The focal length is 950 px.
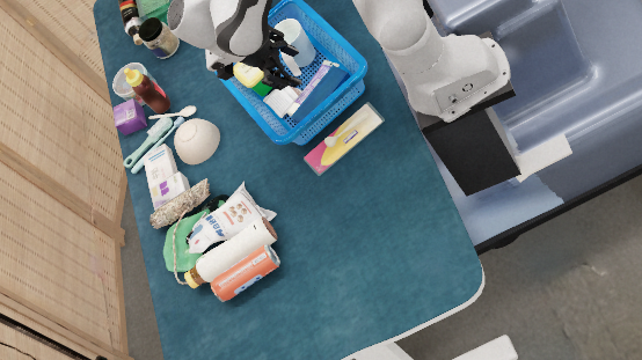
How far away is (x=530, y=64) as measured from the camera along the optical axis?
2.27 m

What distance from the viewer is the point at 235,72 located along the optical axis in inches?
89.95

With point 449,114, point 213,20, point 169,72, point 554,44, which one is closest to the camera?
point 213,20

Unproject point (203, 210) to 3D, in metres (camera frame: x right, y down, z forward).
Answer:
(-0.275, 0.071, 2.218)

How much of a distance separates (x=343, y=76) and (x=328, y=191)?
274 millimetres

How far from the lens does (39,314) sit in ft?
8.72

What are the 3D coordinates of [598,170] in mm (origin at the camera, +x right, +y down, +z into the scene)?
(685, -23, 2385)

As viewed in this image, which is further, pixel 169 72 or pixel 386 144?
pixel 169 72

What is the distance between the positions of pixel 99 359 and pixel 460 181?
37.96 inches

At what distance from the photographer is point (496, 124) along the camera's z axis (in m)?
2.19

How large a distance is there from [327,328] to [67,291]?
1.20 metres

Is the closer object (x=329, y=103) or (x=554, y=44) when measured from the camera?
(x=329, y=103)

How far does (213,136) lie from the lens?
2.29 meters

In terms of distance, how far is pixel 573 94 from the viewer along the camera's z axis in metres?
2.36

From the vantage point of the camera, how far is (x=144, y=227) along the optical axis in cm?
228.1

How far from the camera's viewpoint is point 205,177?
227.0 centimetres

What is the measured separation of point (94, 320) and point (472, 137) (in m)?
1.41
